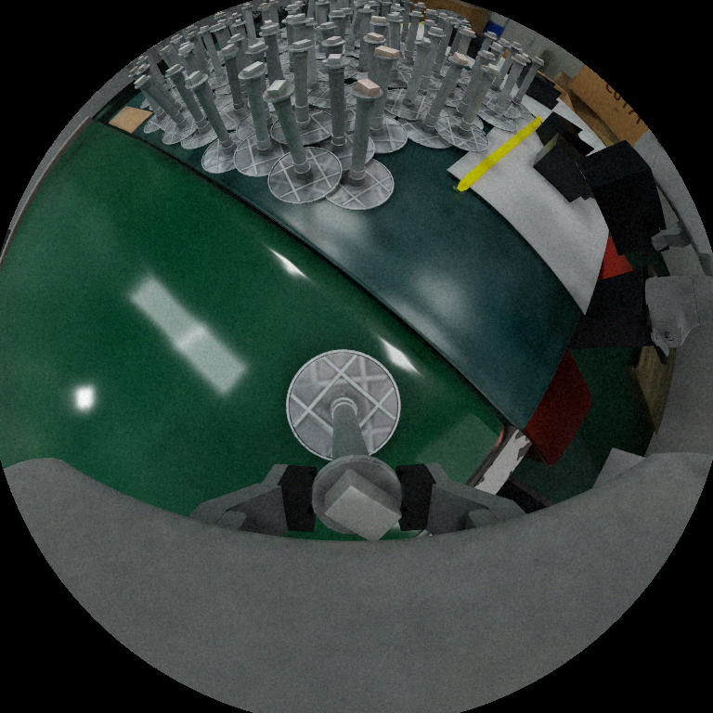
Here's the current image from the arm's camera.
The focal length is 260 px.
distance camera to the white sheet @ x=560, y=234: 288 millimeters
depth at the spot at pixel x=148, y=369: 231 millimeters
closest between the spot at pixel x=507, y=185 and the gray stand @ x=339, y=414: the gray stand @ x=339, y=414
